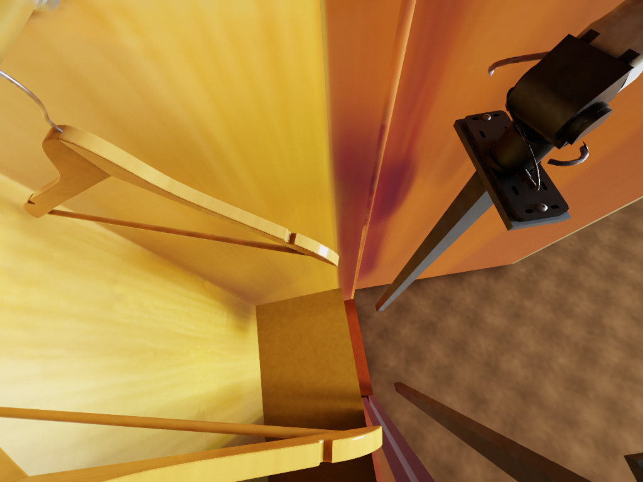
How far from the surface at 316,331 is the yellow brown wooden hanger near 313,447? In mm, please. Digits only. 1100
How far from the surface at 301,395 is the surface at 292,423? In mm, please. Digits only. 114
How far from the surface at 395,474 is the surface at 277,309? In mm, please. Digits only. 872
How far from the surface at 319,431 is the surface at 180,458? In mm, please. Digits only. 118
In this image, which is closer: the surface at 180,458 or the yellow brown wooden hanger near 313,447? surface at 180,458
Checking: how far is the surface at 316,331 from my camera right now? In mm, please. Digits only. 1247
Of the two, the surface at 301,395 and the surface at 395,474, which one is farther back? surface at 301,395
